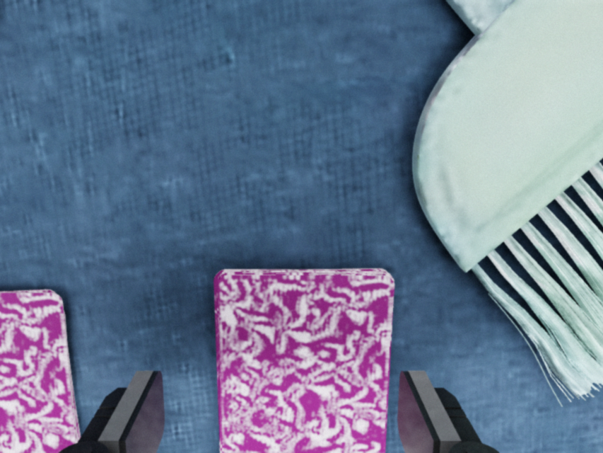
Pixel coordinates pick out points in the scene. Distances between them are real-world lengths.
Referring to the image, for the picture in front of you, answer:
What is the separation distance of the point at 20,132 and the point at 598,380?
203 millimetres

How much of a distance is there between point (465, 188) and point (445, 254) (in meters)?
0.026

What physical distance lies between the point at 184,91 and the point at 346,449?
0.133 metres

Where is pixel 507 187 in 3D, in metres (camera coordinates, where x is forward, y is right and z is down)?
(0.164, 0.062, -0.012)

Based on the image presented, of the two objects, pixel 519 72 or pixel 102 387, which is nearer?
pixel 519 72

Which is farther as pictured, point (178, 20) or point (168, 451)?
point (168, 451)

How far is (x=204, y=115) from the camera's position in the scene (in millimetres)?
166

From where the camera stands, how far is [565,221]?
17.7 cm

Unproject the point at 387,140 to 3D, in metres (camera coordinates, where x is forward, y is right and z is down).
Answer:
(0.169, 0.027, -0.027)

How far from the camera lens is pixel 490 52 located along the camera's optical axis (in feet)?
0.507

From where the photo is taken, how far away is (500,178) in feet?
0.536

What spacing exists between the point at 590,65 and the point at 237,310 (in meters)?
0.128

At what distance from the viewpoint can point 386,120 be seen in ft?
0.551

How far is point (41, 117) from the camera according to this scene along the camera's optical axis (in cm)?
16.5

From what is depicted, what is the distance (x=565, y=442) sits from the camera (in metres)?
0.197

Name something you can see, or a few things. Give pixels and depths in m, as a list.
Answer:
- light green hand brush [545,73]: 0.156 m

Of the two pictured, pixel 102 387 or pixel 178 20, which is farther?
pixel 102 387

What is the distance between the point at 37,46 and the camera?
0.525 ft
